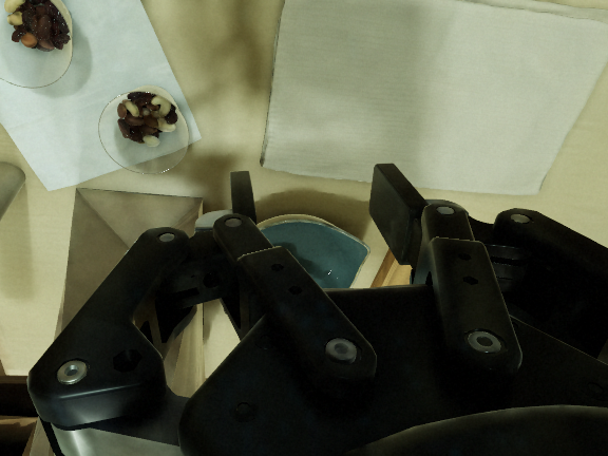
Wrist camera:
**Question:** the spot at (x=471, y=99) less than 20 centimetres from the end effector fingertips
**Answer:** No

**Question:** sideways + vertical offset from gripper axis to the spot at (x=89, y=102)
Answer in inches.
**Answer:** 7.0 to the left, then 2.1 down

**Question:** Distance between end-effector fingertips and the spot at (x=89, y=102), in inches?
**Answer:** 15.3

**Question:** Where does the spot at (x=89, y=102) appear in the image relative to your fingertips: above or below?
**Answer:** Above

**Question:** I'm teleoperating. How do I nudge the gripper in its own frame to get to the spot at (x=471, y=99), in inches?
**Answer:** 9.8 to the right, then 2.2 down, then 13.4 forward

